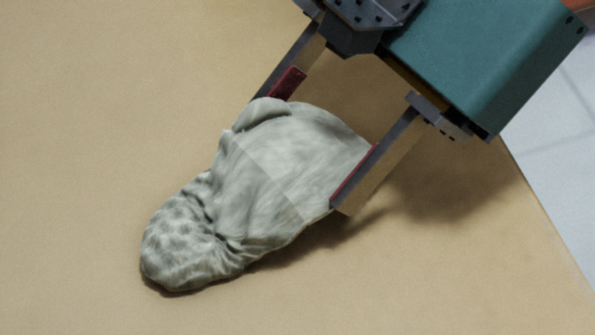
Measured from the camera, the farther of the spot at (173, 64) and the crumpled cloth located at (211, 240) is the spot at (173, 64).
Measured point to point, the spot at (415, 62) and the crumpled cloth located at (211, 240) are 14.4cm apart.
Looking at the spot at (12, 21) and the spot at (139, 332), the camera sits closer to the spot at (139, 332).
